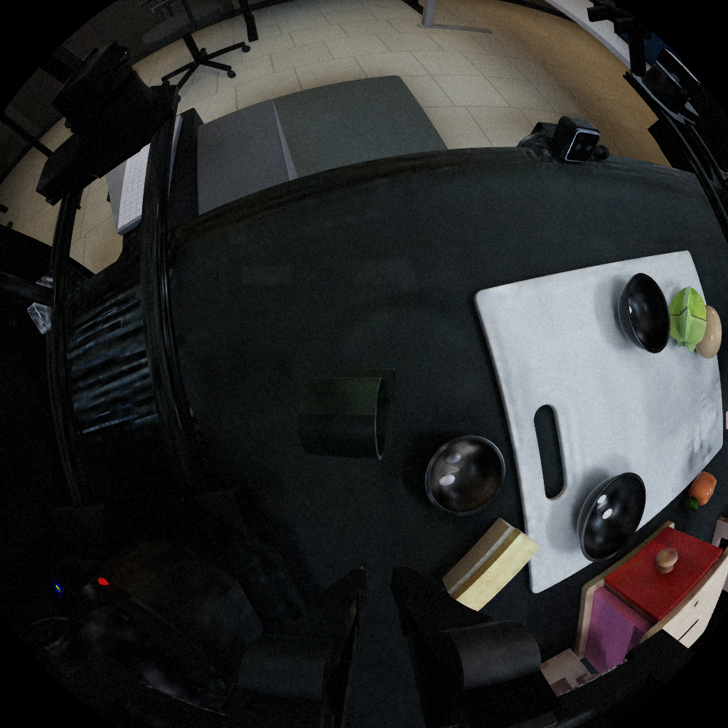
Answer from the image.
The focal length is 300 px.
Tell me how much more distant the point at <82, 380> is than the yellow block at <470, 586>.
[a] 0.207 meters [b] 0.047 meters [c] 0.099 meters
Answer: b
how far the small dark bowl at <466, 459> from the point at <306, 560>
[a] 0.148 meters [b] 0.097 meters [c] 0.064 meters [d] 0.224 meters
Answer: a
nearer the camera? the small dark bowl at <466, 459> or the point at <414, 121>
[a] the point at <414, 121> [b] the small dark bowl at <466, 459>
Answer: b
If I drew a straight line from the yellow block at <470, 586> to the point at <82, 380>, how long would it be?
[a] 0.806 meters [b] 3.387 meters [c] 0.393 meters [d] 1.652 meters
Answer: c
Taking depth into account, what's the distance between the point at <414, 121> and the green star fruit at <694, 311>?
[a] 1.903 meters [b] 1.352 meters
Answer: b
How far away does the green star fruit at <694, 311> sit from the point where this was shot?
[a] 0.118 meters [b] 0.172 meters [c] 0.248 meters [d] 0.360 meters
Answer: b
